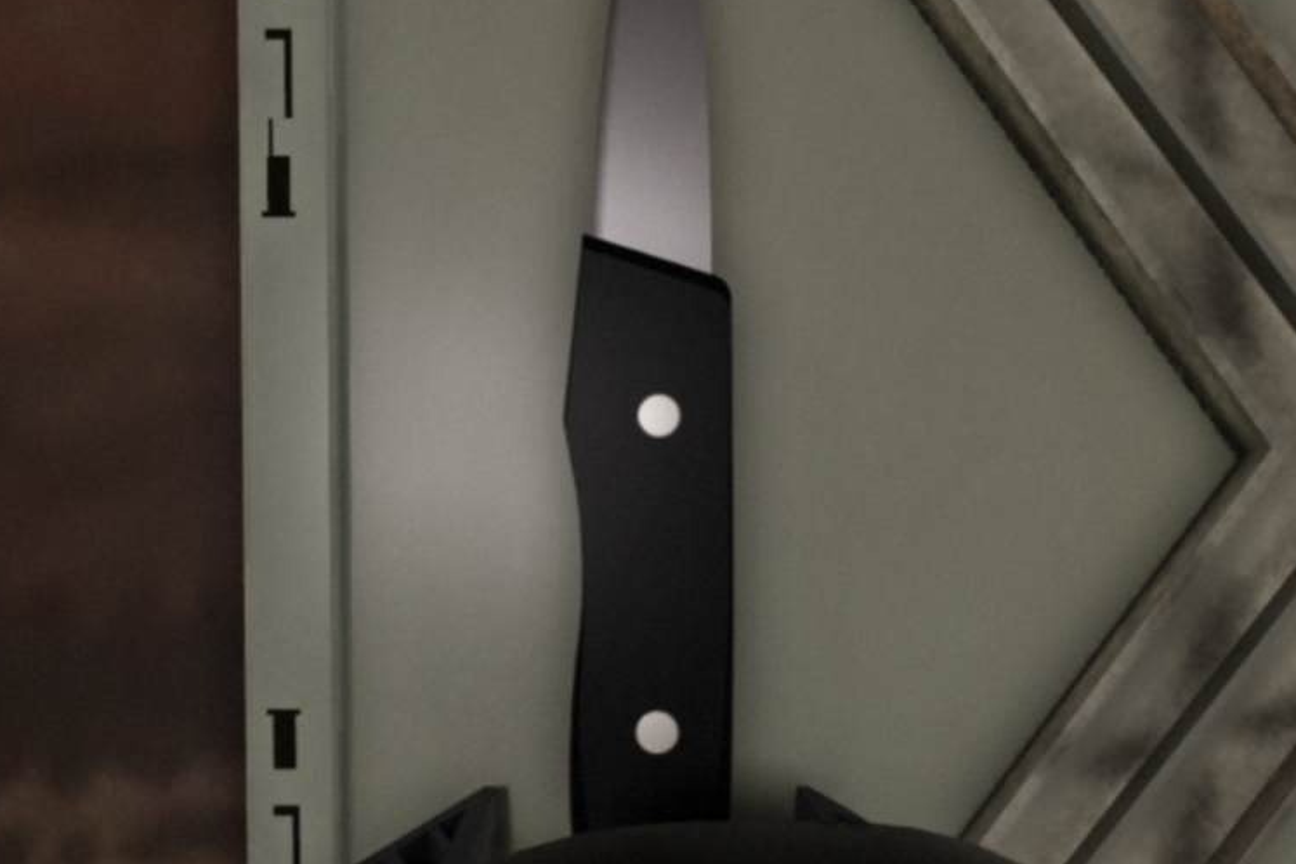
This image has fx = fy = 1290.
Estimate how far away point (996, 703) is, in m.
0.182
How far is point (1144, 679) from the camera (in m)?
0.178
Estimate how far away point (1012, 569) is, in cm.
18.1
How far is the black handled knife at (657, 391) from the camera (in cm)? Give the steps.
Actual size ≈ 2.1 cm
Edge pixels: (565, 393), (731, 391)
Apparent size = √((731 − 565)² + (393 − 391)²) = 166 px
Depth = focal length × actual size / apparent size = 1290 × 2.1 / 166 = 16.3 cm
